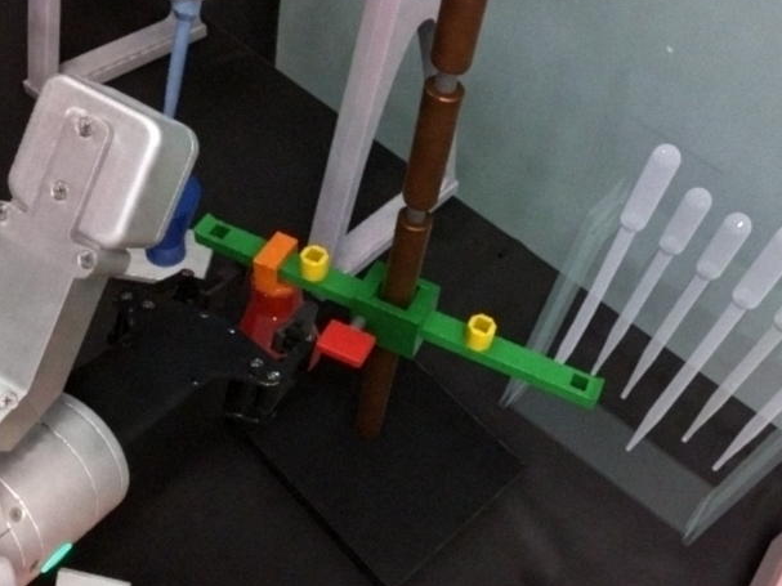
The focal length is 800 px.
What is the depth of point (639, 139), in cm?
88.3
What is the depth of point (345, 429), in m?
0.500
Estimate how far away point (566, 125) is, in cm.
93.2
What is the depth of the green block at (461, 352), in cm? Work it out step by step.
Actual span ≈ 17.5 cm
Endpoints: (277, 276), (592, 406)
Apparent span = √((592 - 277)² + (406 - 276)²) = 341 px
Distance from the camera = focal length × actual span / apparent span = 800 × 17.5 / 341 = 41.1 cm
